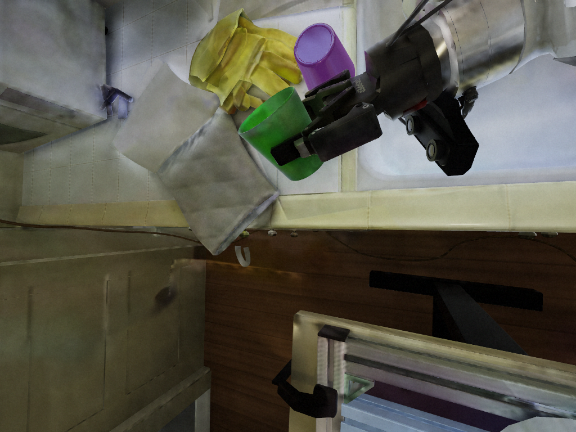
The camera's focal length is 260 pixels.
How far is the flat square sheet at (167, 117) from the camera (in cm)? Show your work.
True size ≈ 20.7 cm
Opposite edges: (137, 164), (190, 84)
Size in the image = √((190 − 137)² + (164 − 84)²) = 96 px
Depth = focal length × true size ÷ size in the image = 260 × 20.7 ÷ 96 = 56.1 cm
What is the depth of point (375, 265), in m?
1.24
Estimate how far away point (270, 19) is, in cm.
45.6
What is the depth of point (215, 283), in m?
1.64
